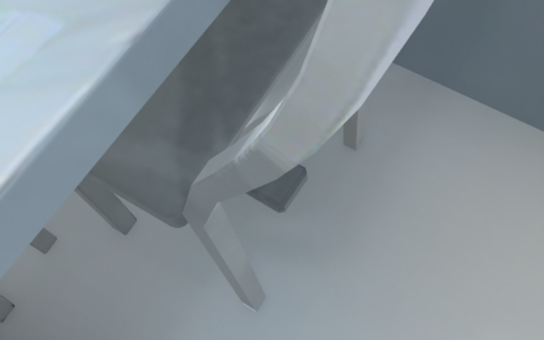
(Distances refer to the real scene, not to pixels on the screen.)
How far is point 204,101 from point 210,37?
0.281 ft

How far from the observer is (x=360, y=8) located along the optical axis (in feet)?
0.554

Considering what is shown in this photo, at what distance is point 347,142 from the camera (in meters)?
1.066

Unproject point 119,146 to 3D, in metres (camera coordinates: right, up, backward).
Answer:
(-0.162, 0.025, -0.618)

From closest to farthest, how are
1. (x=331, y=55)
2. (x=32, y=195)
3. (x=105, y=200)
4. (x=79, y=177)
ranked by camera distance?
(x=331, y=55) → (x=32, y=195) → (x=79, y=177) → (x=105, y=200)

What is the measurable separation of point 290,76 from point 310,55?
10.08 inches

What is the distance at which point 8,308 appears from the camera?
100.0 cm

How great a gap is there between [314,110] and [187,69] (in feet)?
1.434

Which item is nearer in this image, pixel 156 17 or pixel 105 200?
pixel 156 17

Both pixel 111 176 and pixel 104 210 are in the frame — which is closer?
pixel 111 176

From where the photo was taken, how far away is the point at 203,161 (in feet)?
1.968

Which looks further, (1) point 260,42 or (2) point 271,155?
(1) point 260,42

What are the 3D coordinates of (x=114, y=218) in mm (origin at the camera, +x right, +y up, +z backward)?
(-267, -81, -984)

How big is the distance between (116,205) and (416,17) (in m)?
0.871

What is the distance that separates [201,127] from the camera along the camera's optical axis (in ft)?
2.025

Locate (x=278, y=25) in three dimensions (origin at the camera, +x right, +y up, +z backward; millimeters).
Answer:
(7, 166, -665)

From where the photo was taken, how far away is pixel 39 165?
0.863ft

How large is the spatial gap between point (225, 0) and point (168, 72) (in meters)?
0.055

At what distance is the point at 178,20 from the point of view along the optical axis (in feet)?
0.993

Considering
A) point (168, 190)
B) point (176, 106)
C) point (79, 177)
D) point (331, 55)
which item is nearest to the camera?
point (331, 55)

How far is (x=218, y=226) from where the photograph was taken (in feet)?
2.060

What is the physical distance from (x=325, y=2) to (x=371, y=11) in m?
0.533

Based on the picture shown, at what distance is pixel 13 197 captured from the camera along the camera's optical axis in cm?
25.8
